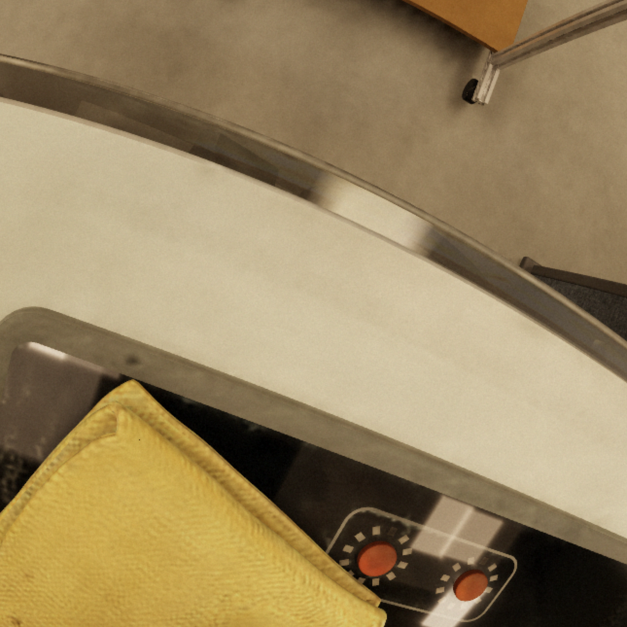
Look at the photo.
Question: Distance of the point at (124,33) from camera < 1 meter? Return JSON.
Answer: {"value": true}

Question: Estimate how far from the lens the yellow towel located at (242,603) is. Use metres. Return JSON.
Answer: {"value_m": 0.12}

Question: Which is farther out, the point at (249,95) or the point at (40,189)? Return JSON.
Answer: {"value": "point at (249,95)"}

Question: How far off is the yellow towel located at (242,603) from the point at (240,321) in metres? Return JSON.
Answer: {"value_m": 0.07}

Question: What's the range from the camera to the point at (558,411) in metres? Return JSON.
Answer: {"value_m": 0.15}

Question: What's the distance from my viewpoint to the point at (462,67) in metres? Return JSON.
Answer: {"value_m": 0.80}

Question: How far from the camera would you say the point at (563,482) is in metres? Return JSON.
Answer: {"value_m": 0.15}

